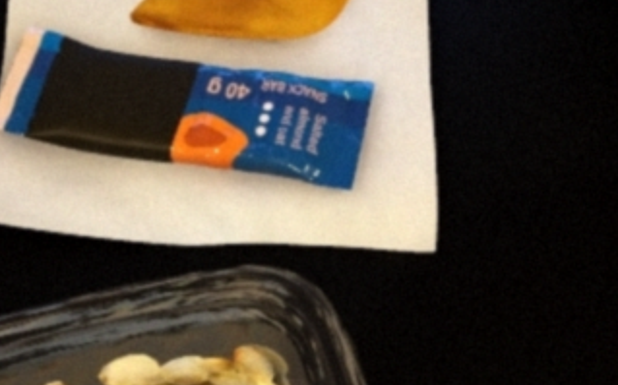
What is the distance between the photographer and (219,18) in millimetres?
545

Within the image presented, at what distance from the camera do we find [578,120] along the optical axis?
53.3cm

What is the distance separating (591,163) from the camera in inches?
20.62

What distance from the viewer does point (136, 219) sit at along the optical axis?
50.8cm

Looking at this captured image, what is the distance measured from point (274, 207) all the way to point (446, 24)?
4.37 inches

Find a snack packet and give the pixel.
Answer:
(185, 126)

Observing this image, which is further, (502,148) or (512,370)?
(502,148)

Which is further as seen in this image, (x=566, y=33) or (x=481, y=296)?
(x=566, y=33)

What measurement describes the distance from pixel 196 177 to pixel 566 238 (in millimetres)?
137

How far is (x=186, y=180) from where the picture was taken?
20.21 inches

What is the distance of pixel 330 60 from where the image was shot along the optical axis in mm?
543

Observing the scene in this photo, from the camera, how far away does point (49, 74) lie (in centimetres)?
52.3

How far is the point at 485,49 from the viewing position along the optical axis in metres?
0.550

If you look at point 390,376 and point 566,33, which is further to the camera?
point 566,33

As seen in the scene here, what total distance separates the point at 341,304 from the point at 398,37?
11.5 cm

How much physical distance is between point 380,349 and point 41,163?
14.3cm

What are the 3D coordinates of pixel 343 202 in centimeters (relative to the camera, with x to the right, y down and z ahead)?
(1.3, 0.4, 50.8)

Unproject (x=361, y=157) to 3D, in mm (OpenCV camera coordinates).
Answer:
(19, -13, 517)
